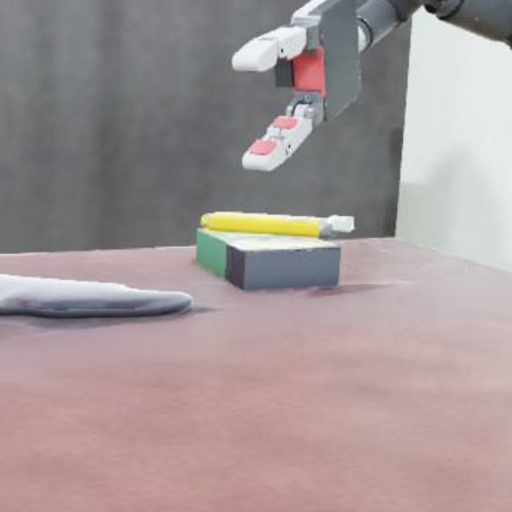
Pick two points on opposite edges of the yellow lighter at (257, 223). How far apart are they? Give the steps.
Real size ≈ 9.9 cm
Opposite edges: (201, 222), (353, 227)
Size in the image = √((353 − 201)² + (227 − 222)²) = 152 px
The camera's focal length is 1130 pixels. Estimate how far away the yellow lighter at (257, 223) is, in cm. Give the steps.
Depth = focal length × real size / size in the image = 1130 × 9.9 / 152 = 73.6 cm
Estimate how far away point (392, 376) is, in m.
0.488
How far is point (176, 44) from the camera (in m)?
2.473
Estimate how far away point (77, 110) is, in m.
2.404
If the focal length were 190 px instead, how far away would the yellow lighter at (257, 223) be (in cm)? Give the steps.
Depth = focal length × real size / size in the image = 190 × 9.9 / 152 = 12.4 cm
